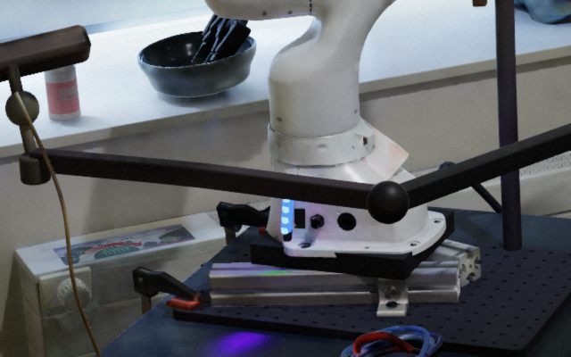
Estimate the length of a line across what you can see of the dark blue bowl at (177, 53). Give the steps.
Physical span ~ 17.4 cm
Opposite edges: (138, 64), (250, 64)
Span in pixels = 250 - 138 = 112 px
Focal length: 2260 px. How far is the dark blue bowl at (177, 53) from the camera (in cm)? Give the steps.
Depth = focal length * physical span / span in pixels = 2260 * 17.4 / 112 = 351.1 cm
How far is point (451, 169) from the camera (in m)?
2.114
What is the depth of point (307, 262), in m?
2.758
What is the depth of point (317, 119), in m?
2.725
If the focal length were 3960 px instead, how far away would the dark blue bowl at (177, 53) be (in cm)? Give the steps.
Depth = focal length * physical span / span in pixels = 3960 * 17.4 / 112 = 615.2 cm
